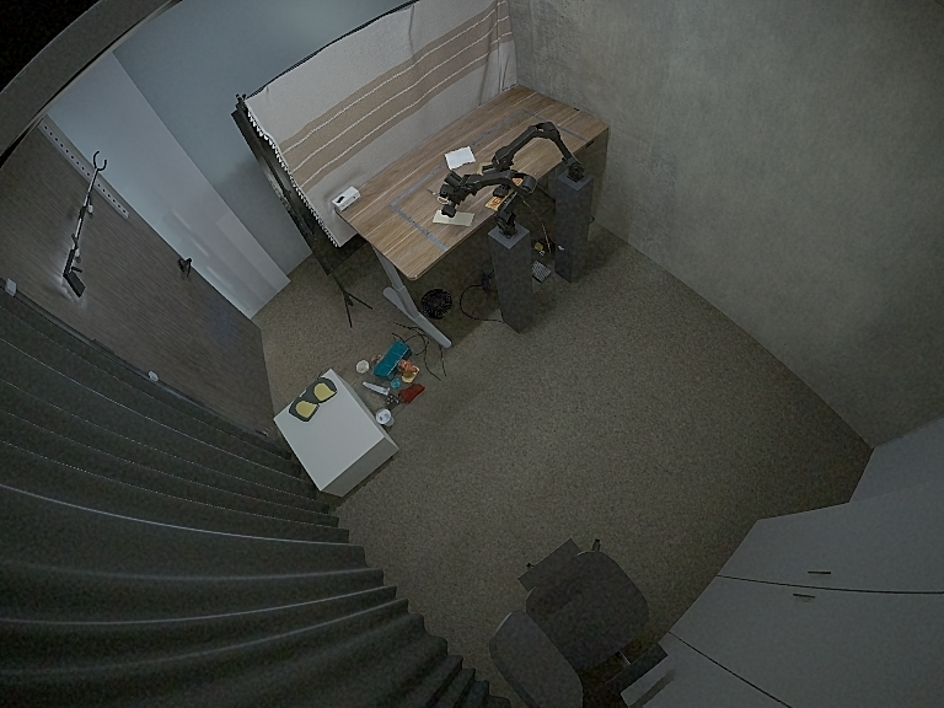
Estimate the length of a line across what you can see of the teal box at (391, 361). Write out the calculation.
True span ≈ 27.3 cm
Endpoints: (378, 378), (406, 344)
Span in pixels = √((406 - 378)² + (378 - 344)²) = 44 px
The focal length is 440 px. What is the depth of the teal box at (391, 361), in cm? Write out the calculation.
Distance from the camera = focal length × true span / span in pixels = 440 × 27.3 / 44 = 273.0 cm
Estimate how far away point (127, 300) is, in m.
1.56
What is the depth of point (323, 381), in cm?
243.9
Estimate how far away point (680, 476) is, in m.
2.22
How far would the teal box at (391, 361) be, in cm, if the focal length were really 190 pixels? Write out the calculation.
Distance from the camera = focal length × true span / span in pixels = 190 × 27.3 / 44 = 117.9 cm
